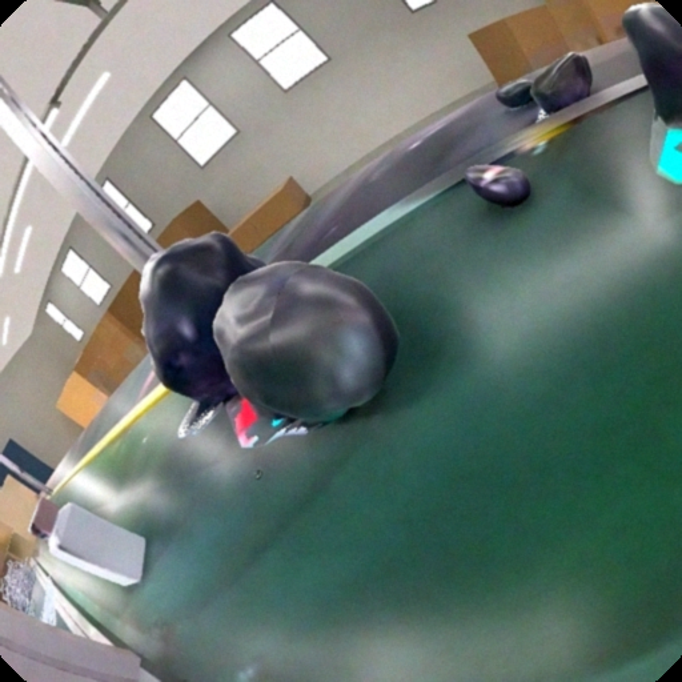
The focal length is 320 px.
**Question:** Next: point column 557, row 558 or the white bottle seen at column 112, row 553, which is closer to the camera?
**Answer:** Point column 557, row 558

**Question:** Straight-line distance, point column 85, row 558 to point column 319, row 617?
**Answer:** 0.24 m

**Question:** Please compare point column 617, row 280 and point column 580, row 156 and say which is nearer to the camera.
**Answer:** Point column 617, row 280

